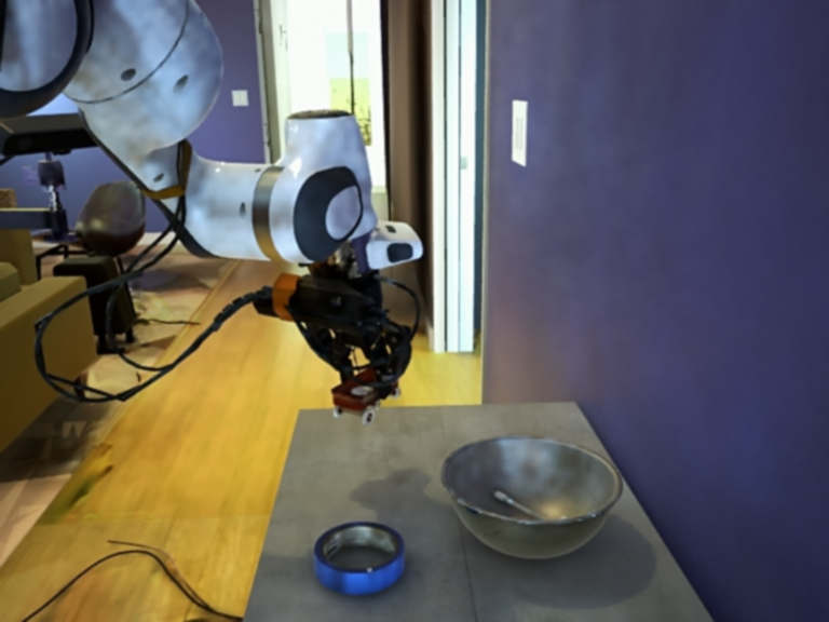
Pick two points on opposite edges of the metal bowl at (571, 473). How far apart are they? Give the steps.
Physical size ≈ 17.5 cm
Edge pixels: (450, 496), (619, 496)
Apparent size = 619 − 450 = 169 px
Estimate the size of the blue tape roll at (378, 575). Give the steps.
Physical size ≈ 9.3 cm
Edge pixels: (314, 558), (404, 558)
Apparent size = 404 − 314 = 90 px
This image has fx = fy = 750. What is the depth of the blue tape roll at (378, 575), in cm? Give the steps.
Distance = focal length × physical size / apparent size = 750 × 9.3 / 90 = 77.5 cm
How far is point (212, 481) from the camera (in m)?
2.516
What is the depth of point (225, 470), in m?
2.588
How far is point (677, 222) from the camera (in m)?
0.792
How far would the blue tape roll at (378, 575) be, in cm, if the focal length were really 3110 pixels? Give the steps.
Distance = focal length × physical size / apparent size = 3110 × 9.3 / 90 = 321.4 cm
